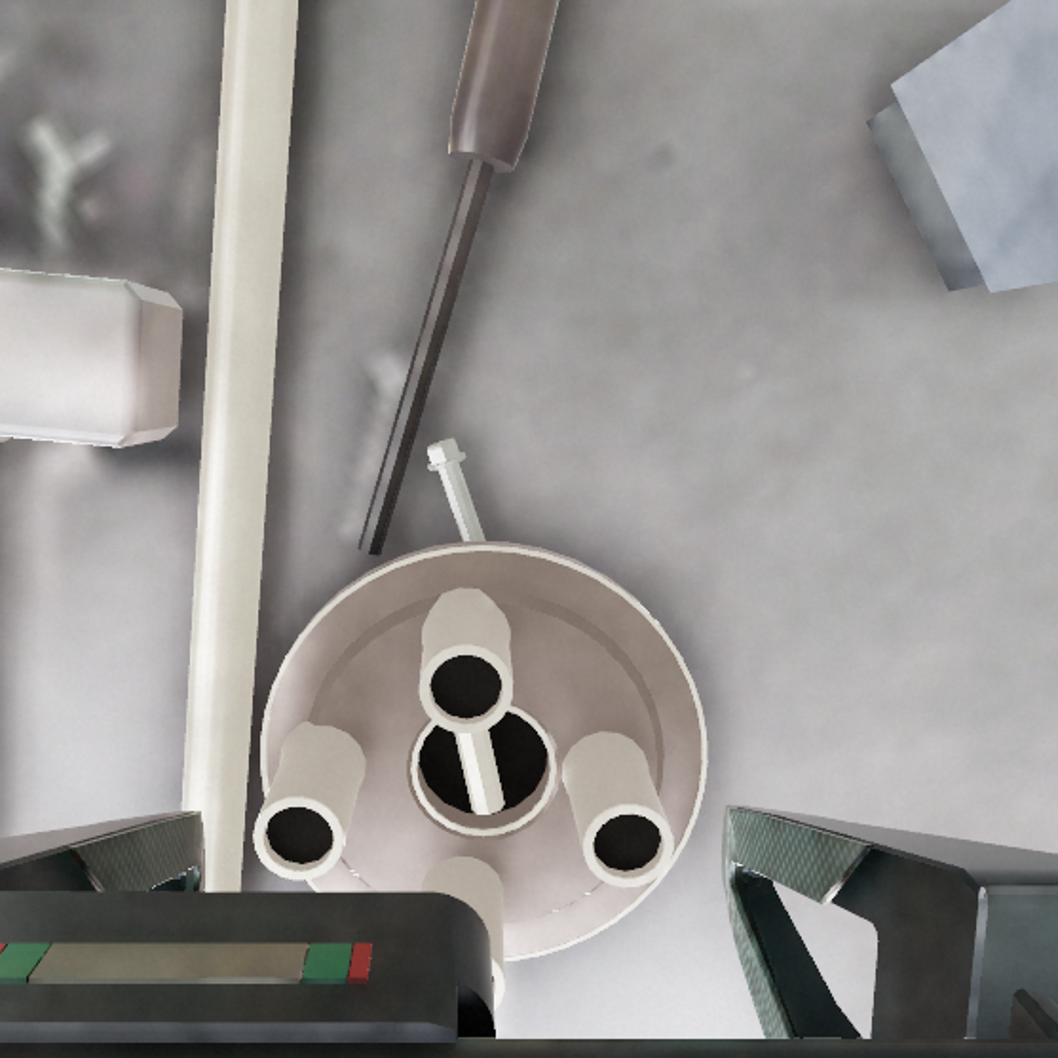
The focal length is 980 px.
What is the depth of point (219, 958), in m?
0.08
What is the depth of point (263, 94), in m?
0.18
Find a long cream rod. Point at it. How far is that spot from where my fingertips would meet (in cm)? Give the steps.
Where the fingertips would meet: pixel (467, 853), depth ≈ 17.3 cm
Long cream rod: pixel (251, 363), depth ≈ 18.7 cm
Ahead = object depth - fingertip depth = 18.7 - 17.3 = 1.4 cm
Right of the fingertips ≈ -4.1 cm
Down from the fingertips ≈ -8.9 cm
Distance = sqrt(ahead^2 + right^2 + down^2) = sqrt(1.4^2 + (-4.1)^2 + (-8.9)^2) = 9.9 cm
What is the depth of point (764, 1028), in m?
0.15
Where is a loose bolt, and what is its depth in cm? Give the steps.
Pixel: (456, 491)
Edge pixels: (441, 441), (465, 541)
Span in pixels = sqrt((465 - 441)^2 + (541 - 441)^2) = 103 px
Actual span ≈ 2.2 cm
Depth = focal length * actual span / span in pixels = 980 * 2.2 / 103 = 20.9 cm
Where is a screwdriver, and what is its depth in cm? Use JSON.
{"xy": [485, 103], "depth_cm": 17.9}
